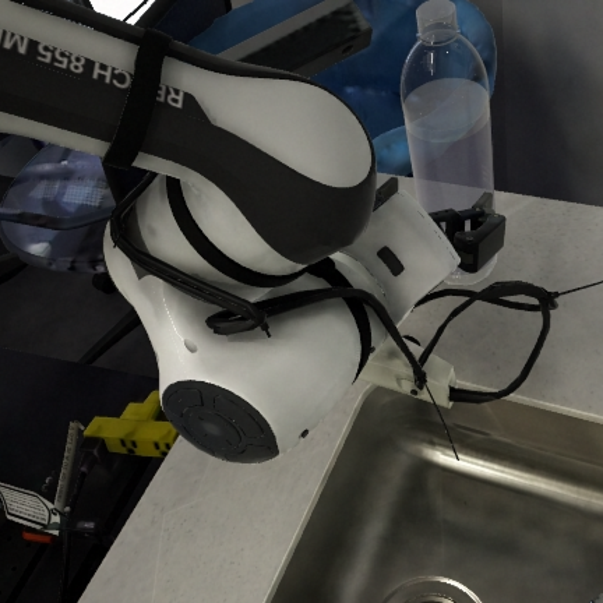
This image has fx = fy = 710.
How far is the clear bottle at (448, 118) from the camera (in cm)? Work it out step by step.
Actual span ≈ 7.1 cm
Endpoints: (405, 121), (491, 117)
Apparent span = √((491 - 405)² + (121 - 117)²) = 86 px
Distance = focal length × actual span / apparent span = 710 × 7.1 / 86 = 58.6 cm
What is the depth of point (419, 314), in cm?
70.9
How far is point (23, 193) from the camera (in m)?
1.557
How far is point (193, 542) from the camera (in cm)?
59.6
